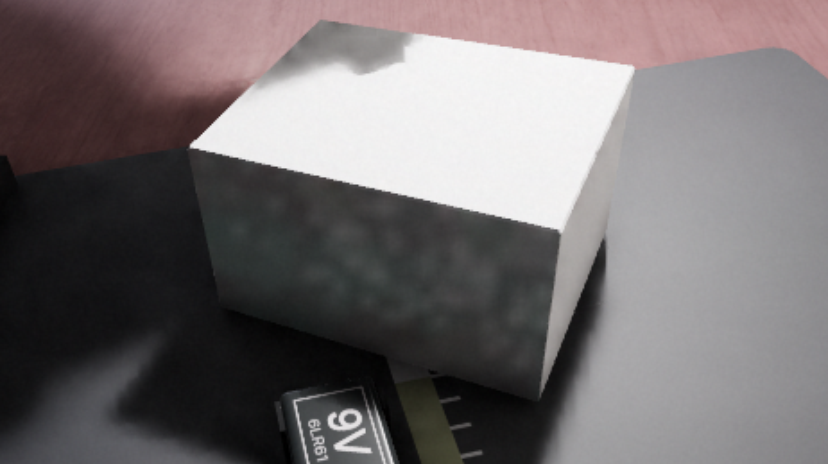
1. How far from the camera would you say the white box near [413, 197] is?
0.213 metres
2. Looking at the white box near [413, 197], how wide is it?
0.125 metres
